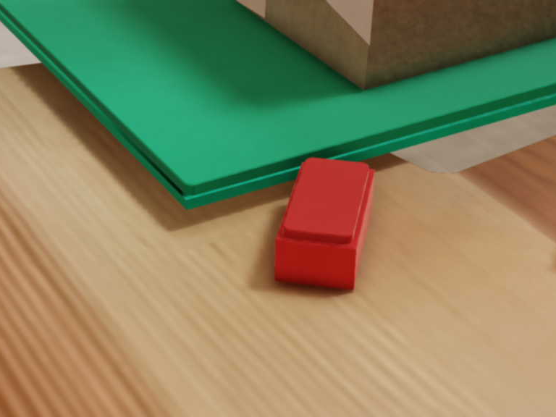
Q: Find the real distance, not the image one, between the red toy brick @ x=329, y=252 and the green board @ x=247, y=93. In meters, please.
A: 0.068 m.
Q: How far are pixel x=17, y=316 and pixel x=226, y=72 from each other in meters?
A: 0.094 m.
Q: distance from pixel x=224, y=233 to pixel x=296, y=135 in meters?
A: 0.031 m.
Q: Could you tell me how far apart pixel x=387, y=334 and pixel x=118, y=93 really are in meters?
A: 0.099 m.
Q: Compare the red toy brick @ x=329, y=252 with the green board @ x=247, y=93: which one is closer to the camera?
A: The red toy brick.
